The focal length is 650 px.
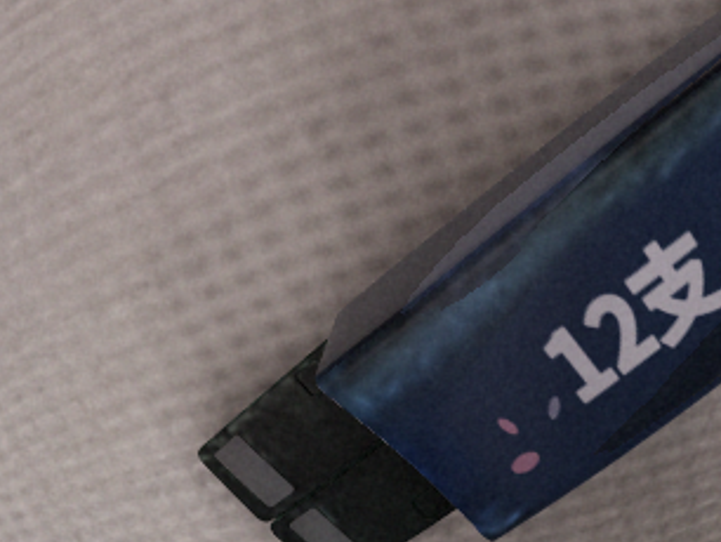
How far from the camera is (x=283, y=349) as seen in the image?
0.602 ft

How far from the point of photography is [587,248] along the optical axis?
114 millimetres

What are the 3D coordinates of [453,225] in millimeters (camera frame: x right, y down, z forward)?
(21, -11, 147)

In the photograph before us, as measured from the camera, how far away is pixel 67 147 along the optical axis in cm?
17.3

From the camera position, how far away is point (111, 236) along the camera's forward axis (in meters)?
0.179

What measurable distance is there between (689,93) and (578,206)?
30 mm

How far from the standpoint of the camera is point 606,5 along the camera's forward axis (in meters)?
0.154

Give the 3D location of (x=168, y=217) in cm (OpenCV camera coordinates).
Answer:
(-5.4, -1.5, 17.7)

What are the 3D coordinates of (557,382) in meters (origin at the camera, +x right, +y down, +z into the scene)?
(0.039, 0.022, 0.122)

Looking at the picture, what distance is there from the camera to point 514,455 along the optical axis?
0.420 feet

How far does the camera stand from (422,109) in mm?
165

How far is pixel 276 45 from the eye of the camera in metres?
0.163

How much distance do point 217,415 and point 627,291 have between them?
127 millimetres

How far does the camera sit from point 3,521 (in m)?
0.209

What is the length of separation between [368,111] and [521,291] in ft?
0.235
